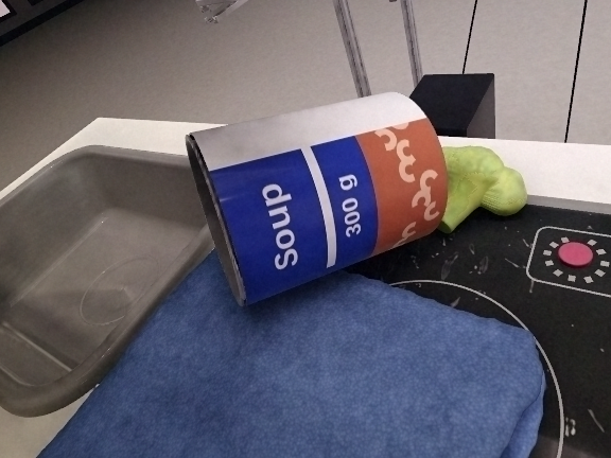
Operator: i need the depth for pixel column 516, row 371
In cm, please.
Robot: 11.8 centimetres
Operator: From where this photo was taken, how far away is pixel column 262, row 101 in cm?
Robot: 197.3 centimetres
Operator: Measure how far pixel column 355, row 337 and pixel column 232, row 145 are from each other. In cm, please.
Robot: 7.7 centimetres
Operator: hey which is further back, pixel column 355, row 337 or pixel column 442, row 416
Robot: pixel column 355, row 337
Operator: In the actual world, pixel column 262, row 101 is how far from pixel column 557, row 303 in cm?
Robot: 195.7 centimetres
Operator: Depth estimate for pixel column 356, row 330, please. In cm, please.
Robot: 14.5 centimetres
